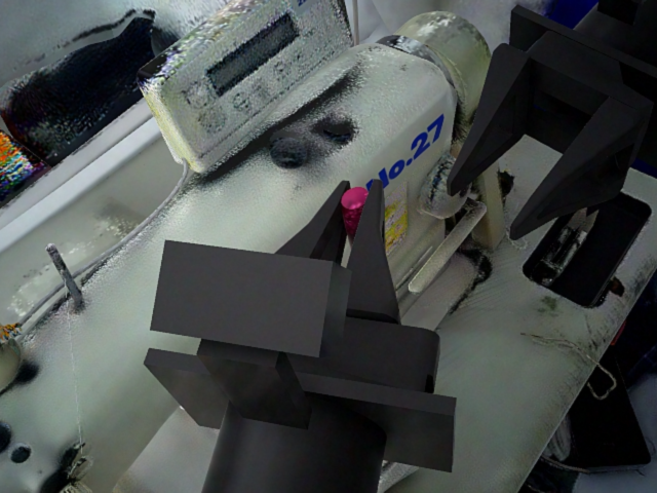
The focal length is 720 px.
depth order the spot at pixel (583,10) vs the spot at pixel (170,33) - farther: spot at pixel (583,10)
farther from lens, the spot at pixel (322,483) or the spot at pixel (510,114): spot at pixel (510,114)
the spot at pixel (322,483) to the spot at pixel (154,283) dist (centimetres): 20.0
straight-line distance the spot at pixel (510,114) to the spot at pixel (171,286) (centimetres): 27.9
